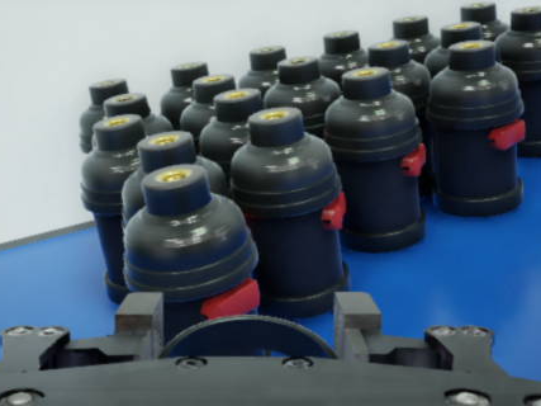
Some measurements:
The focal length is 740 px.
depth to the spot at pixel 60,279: 33 centimeters
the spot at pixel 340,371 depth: 11 centimeters
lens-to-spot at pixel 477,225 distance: 32 centimeters
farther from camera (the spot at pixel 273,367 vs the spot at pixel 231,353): The spot at pixel 231,353
